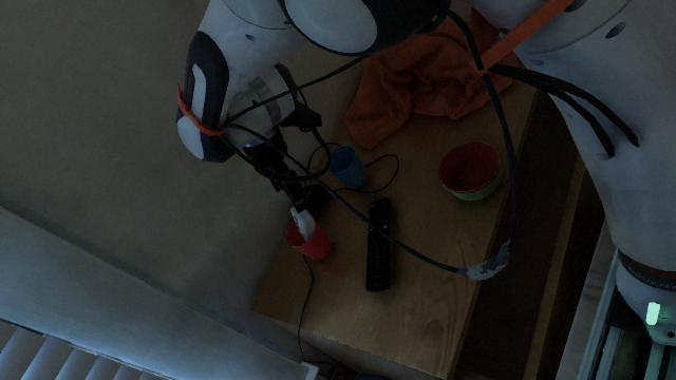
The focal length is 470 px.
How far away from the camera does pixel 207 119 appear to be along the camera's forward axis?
0.580 metres

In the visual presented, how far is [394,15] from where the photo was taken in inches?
11.87

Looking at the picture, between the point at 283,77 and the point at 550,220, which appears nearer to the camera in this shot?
the point at 283,77

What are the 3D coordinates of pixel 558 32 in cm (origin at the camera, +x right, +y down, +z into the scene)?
(14.6, -10.5, 31.4)

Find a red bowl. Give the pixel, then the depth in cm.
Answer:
[472,159], 97.2 cm

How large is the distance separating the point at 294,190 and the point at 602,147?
545 mm

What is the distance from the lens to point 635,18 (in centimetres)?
30.6

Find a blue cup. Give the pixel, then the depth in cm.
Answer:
(352, 165), 104.0 cm

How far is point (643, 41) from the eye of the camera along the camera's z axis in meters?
0.316

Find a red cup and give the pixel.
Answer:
(323, 245)

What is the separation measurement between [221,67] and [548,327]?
662 mm

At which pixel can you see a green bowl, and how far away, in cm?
(490, 187), 89.0 cm

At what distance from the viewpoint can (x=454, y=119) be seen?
107.1cm

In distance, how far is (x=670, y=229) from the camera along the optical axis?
364 millimetres

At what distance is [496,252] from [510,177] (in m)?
0.842

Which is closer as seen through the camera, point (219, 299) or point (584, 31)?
point (584, 31)

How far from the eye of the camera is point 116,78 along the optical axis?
2.654ft

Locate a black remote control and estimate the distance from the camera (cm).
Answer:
(381, 274), 91.2 cm

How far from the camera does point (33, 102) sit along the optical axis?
2.336ft

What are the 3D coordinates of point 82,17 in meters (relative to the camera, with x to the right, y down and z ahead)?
(-0.409, -0.277, 0.758)

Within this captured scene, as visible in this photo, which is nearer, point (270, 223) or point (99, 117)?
point (99, 117)

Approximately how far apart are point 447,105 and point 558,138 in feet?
1.077
